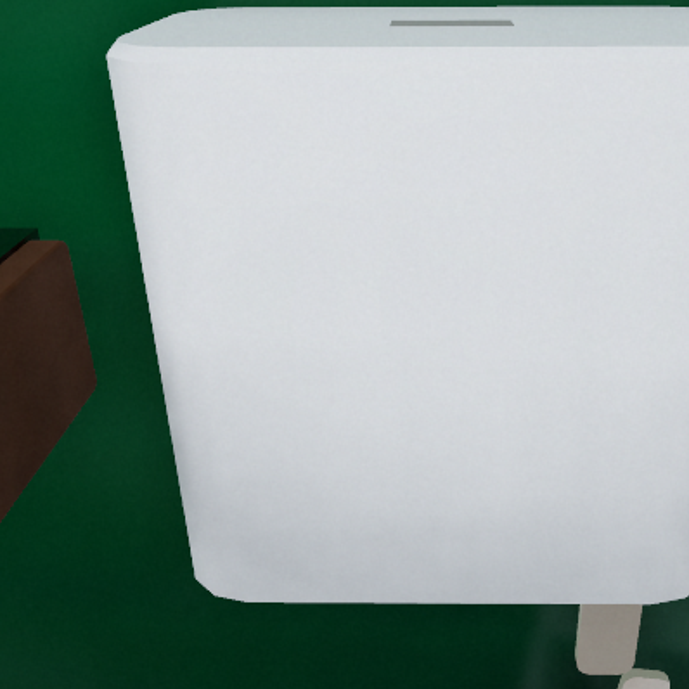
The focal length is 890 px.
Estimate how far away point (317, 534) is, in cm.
7.9
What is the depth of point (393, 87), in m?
0.061
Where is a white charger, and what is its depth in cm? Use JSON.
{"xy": [544, 300], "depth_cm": 6.8}
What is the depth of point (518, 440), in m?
0.075
